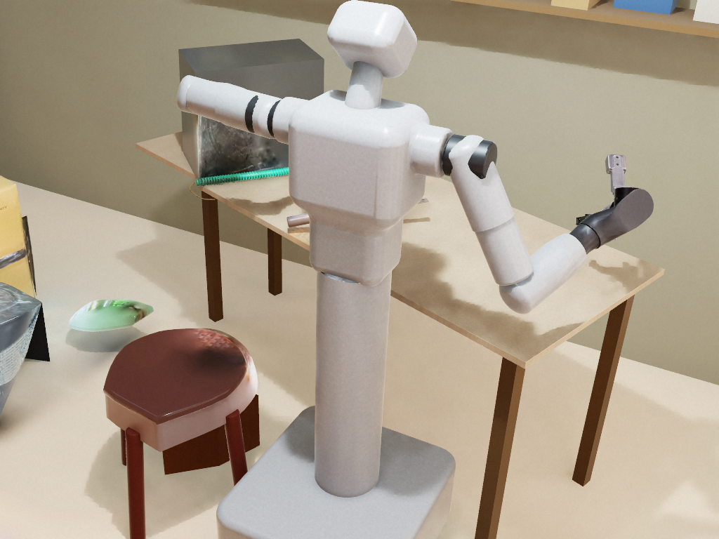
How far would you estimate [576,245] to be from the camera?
171.1 cm

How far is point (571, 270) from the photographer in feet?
5.57

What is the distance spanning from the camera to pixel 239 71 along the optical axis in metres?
2.41

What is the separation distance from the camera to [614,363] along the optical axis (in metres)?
2.30

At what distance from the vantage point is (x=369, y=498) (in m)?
2.10

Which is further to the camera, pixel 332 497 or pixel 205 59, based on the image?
pixel 205 59

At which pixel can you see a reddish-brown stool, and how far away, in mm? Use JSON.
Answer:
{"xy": [149, 407], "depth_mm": 2070}

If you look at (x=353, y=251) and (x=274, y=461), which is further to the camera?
(x=274, y=461)

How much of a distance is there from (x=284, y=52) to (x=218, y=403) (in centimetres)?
111.7

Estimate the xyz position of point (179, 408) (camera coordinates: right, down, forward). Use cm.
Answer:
(-45.3, 34.9, 207.3)

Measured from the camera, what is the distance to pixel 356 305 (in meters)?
1.81

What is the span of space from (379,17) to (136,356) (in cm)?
118.0

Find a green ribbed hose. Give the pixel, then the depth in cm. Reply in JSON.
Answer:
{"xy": [246, 175], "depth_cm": 252.0}

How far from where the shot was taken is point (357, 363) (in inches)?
74.33

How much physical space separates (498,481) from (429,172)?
33.31 inches

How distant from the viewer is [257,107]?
1762 millimetres

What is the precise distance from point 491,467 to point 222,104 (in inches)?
42.48

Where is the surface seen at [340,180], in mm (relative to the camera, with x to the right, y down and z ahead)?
(-39, -178, 1652)

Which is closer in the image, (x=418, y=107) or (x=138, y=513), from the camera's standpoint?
(x=418, y=107)
